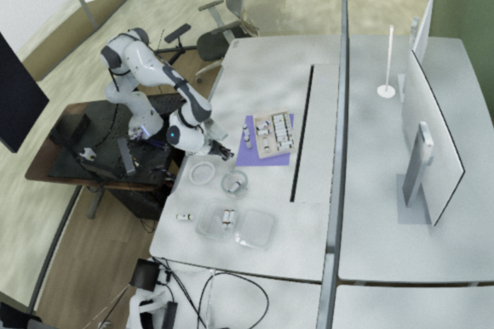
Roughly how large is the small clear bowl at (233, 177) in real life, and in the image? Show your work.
True span: about 12.8 cm
Opposite edges: (234, 170), (234, 198)
Span in pixels = 198 - 170 = 28 px
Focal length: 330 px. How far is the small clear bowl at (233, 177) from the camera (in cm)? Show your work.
Depth = focal length * true span / span in pixels = 330 * 12.8 / 28 = 150.9 cm
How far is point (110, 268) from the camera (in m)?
2.11
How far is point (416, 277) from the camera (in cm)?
110.9
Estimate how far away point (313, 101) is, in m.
1.75
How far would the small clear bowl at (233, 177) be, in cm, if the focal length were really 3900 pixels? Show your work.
Depth = focal length * true span / span in pixels = 3900 * 12.8 / 28 = 1782.9 cm
